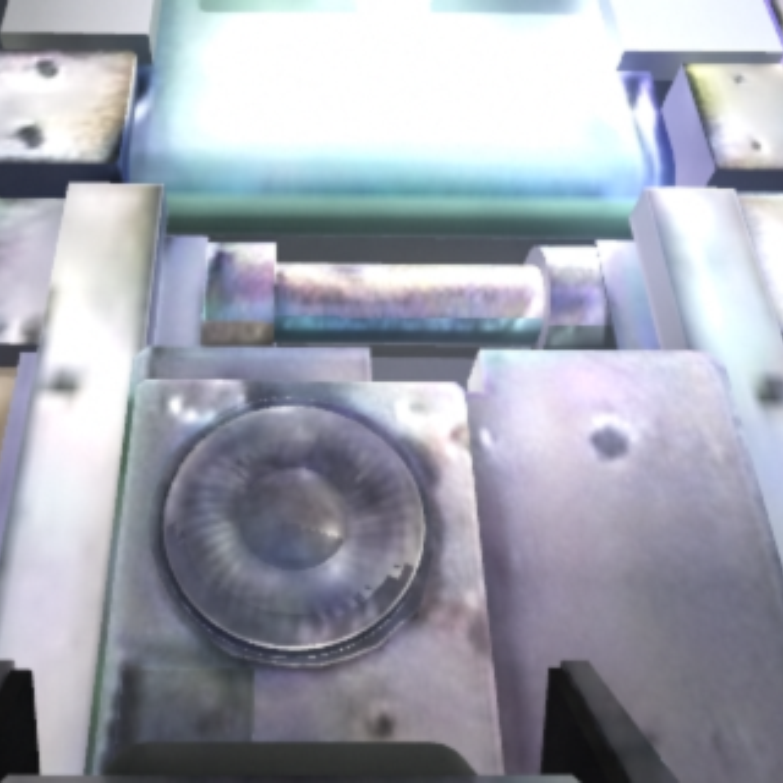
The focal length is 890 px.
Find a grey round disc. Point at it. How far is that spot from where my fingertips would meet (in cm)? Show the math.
Where the fingertips would meet: pixel (287, 733), depth: about 13.5 cm
Grey round disc: pixel (255, 544), depth: about 15.0 cm
Ahead = object depth - fingertip depth = 15.0 - 13.5 = 1.5 cm
Right of the fingertips: about -0.5 cm
Down from the fingertips: about -2.6 cm
Distance = sqrt(ahead^2 + right^2 + down^2) = sqrt(1.5^2 + (-0.5)^2 + (-2.6)^2) = 3.0 cm
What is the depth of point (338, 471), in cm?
15.7
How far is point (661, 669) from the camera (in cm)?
15.2
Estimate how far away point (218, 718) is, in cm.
13.8
